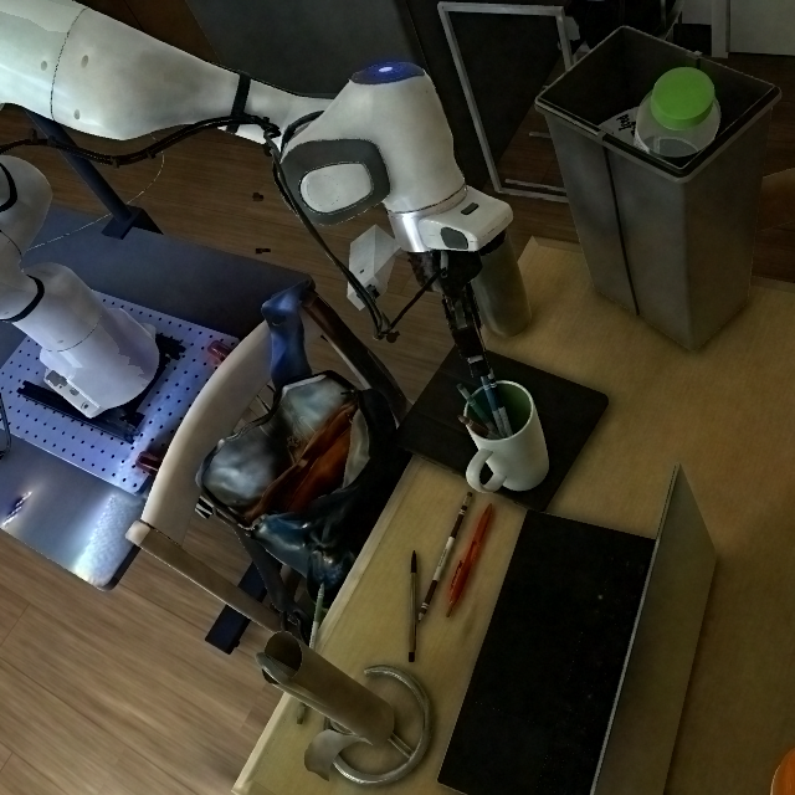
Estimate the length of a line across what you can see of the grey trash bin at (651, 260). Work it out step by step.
Actual span ≈ 36.1 cm
Edges: (624, 306), (667, 42)
Span in the image = √((667 - 624)² + (306 - 42)²) = 267 px
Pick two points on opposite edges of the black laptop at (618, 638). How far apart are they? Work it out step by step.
Actual span ≈ 23.6 cm
Edges: (493, 610), (694, 656)
Span in the image = √((694 - 493)² + (656 - 610)²) = 206 px
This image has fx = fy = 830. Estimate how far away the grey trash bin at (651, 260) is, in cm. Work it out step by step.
Depth = focal length · actual span / span in the image = 830 · 36.1 / 267 = 112.2 cm
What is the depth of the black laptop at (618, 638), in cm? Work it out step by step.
Depth = focal length · actual span / span in the image = 830 · 23.6 / 206 = 95.1 cm
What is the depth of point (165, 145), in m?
0.86
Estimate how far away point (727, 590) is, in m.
0.96
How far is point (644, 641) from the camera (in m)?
0.77
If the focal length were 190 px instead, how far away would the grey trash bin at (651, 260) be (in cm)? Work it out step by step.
Depth = focal length · actual span / span in the image = 190 · 36.1 / 267 = 25.7 cm
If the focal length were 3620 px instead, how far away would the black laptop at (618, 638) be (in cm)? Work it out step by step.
Depth = focal length · actual span / span in the image = 3620 · 23.6 / 206 = 414.7 cm
